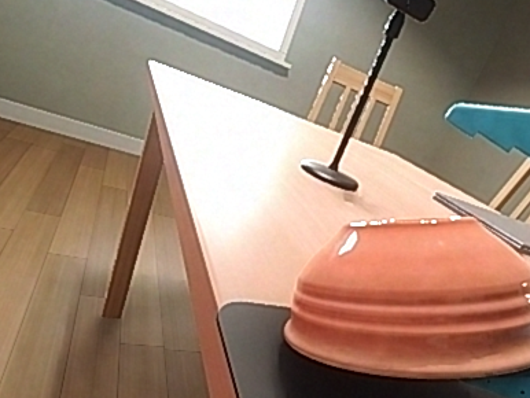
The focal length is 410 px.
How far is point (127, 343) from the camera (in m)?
1.18
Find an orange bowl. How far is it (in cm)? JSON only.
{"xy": [445, 306], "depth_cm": 11.9}
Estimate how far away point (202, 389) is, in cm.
114.0
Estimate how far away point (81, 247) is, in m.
1.53
